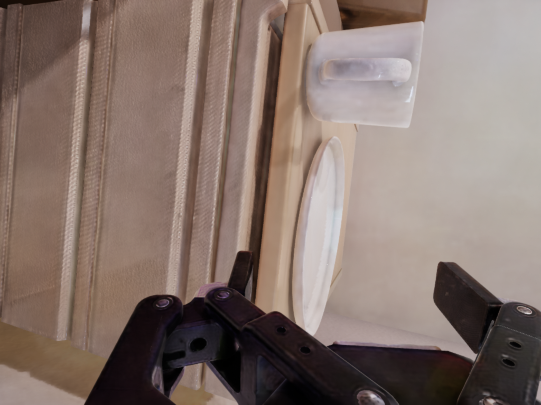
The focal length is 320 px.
How far away does the plate at 317,189 sit from the point where this was shot in mm? Tell me briefly.
Answer: 401 millimetres.
distance camera the spot at pixel 361,163
Measure in mm. Answer in a sentence.
Answer: It's about 847 millimetres away.
i need the depth for the spot at pixel 37,310
Measure in mm. Tell me briefly.
Answer: Looks like 380 millimetres.
Of the spot at pixel 409,401 and the cup at 336,69, which is a longer way from the camera? Answer in a sentence.
Answer: The cup at 336,69 lies farther out.
Is the spot at pixel 517,117 further away from the camera than the spot at pixel 97,257? Answer yes or no.
Answer: Yes.
So how far away from us is the spot at pixel 456,8 in this picture in mm? Tell me briefly.
Answer: About 780 millimetres.
depth of the spot at pixel 288,143
Measure in mm. Tell me briefly.
Answer: Approximately 298 millimetres.
